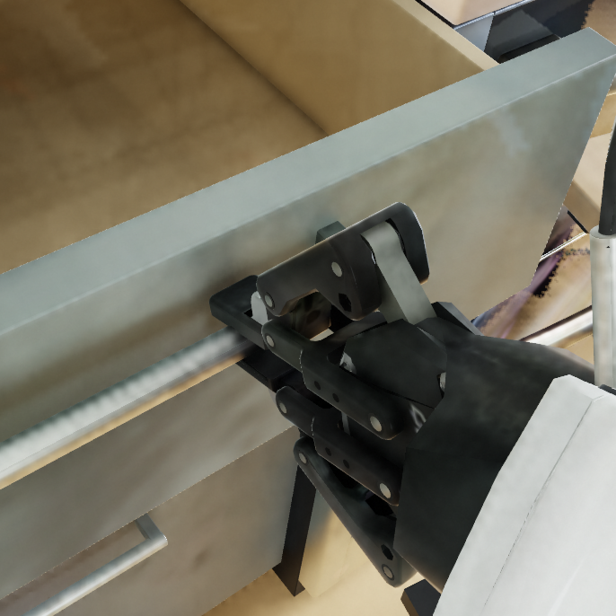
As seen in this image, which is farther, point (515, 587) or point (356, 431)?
point (356, 431)

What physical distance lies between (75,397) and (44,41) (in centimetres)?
35.6

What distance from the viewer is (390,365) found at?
266 mm

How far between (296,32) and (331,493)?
33.8cm

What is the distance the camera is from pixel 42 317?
12.07 inches

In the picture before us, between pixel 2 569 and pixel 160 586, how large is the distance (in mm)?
560

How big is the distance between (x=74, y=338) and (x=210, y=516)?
1.970 ft

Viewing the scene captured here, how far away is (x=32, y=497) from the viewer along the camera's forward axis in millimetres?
373

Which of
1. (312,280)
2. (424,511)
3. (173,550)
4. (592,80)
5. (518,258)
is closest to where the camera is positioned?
(424,511)

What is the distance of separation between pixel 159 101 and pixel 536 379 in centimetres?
42.0

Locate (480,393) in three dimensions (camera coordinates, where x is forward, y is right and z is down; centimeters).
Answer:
(23.7, 4.3, 2.1)

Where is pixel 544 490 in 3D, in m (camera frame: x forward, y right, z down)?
(0.155, 0.038, 0.030)

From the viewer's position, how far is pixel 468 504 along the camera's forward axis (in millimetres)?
227

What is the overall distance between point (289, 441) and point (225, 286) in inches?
21.75

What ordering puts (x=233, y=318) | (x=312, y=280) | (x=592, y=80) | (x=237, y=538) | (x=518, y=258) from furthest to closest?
(x=237, y=538)
(x=518, y=258)
(x=592, y=80)
(x=233, y=318)
(x=312, y=280)

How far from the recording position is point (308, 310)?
0.307 m

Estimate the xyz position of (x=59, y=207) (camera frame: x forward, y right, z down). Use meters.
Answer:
(0.532, -0.135, -0.054)

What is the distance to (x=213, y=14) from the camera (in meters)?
0.645

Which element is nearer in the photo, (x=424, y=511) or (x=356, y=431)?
(x=424, y=511)

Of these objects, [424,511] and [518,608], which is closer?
[518,608]

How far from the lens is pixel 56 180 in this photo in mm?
546

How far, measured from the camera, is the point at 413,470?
0.786 feet

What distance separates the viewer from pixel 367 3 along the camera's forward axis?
0.513 m
